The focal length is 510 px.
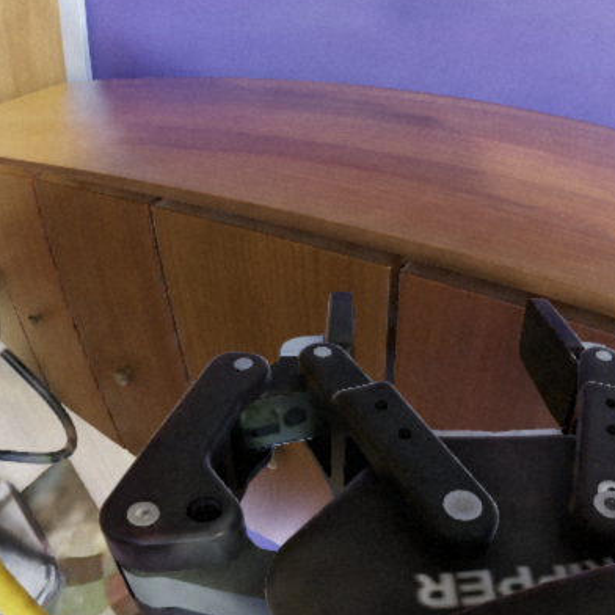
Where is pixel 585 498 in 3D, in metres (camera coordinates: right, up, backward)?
(0.043, -0.030, -0.067)

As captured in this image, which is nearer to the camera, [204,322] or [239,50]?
[204,322]

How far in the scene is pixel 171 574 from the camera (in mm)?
72

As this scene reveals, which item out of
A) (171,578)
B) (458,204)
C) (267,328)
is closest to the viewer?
(171,578)

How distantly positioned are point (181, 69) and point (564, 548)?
35.49 inches

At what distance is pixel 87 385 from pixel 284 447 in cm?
31.0

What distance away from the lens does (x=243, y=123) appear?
1.517 feet

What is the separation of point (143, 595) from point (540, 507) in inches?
2.69

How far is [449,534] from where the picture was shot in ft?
0.213

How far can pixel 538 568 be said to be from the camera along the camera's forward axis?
6.3 centimetres

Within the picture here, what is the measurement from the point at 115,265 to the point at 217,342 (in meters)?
0.111

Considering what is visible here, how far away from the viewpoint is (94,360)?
51.0 centimetres

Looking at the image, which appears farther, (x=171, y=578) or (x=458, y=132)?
(x=458, y=132)

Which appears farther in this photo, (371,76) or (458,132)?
(371,76)

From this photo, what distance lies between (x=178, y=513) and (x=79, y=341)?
491mm

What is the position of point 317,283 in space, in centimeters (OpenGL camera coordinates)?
(0.5, 1.3, -27.0)

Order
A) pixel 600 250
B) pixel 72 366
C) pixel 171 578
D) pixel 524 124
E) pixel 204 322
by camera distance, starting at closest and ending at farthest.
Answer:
pixel 171 578
pixel 600 250
pixel 204 322
pixel 524 124
pixel 72 366

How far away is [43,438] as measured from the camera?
1.180 metres

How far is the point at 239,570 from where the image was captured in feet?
0.241

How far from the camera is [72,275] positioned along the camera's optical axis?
1.452 feet

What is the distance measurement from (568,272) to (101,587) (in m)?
1.766

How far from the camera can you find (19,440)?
111.5 centimetres

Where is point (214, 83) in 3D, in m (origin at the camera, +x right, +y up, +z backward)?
(-0.142, 0.322, -0.690)
